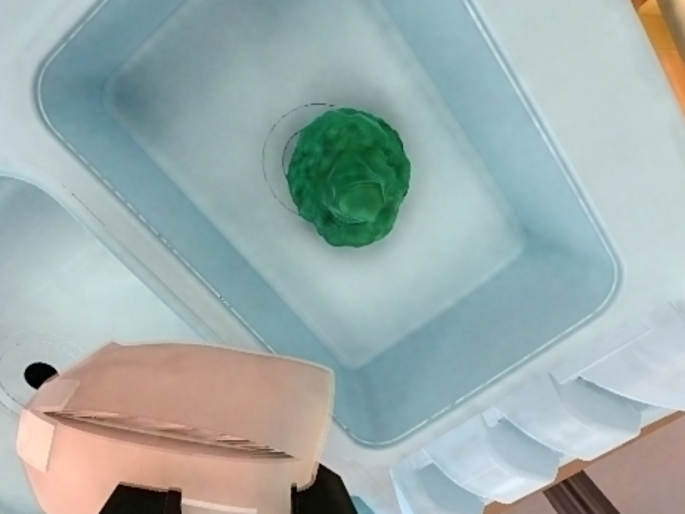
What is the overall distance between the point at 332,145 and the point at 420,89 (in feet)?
0.17

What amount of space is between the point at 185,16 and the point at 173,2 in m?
0.01

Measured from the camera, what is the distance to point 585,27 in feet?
0.47

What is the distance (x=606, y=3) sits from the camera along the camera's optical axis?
14.1cm

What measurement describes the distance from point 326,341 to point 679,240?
5.43 inches

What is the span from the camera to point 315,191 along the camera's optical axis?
6.69 inches

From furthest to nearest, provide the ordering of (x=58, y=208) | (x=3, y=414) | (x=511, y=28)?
(x=3, y=414)
(x=58, y=208)
(x=511, y=28)

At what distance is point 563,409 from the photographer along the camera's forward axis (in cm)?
17.2

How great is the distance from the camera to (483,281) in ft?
0.74

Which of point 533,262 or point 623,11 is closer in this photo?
point 623,11

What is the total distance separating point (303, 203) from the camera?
17.8 centimetres

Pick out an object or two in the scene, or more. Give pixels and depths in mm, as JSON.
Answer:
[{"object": "green broccoli", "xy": [360, 148], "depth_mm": 169}]

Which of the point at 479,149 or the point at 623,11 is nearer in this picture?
the point at 623,11

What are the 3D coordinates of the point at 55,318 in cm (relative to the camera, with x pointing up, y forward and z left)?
(-3.0, 19.2, 14.0)

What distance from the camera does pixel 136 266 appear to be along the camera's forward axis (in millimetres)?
138

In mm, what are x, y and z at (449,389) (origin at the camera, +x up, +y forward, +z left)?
(-54, 192, -41)

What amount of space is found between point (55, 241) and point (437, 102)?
0.18m

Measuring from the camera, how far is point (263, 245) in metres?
0.20
